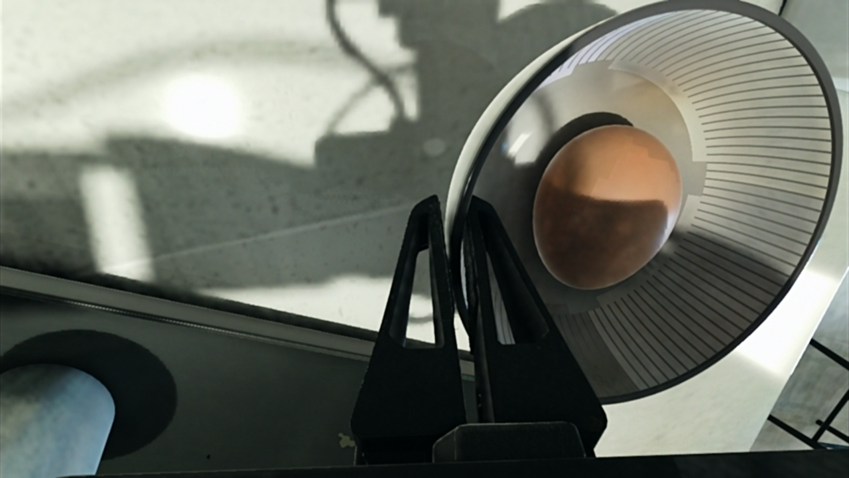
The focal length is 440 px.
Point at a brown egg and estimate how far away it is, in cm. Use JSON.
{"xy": [607, 170], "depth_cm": 12.3}
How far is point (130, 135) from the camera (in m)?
0.180
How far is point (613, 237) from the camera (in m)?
0.125
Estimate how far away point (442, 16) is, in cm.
19.3
